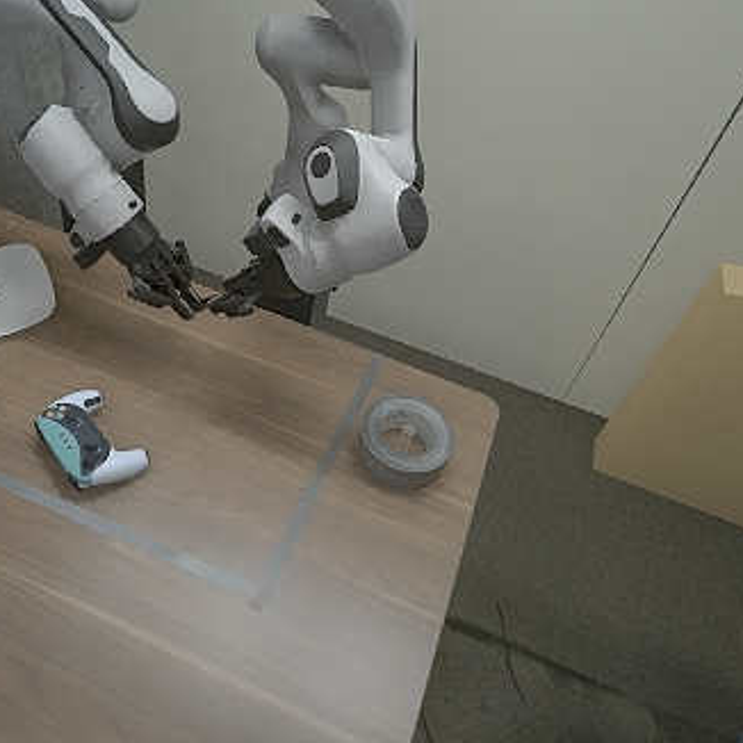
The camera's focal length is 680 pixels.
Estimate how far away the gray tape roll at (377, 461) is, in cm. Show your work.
Actual size ≈ 13.6 cm
Edge pixels: (360, 420), (446, 463)
Size in pixels = √((446 − 360)² + (463 − 420)²) = 96 px
Depth = focal length × actual size ÷ size in pixels = 680 × 13.6 ÷ 96 = 96.3 cm
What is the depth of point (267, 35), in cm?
113.6
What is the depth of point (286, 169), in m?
1.33
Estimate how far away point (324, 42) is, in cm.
113.4
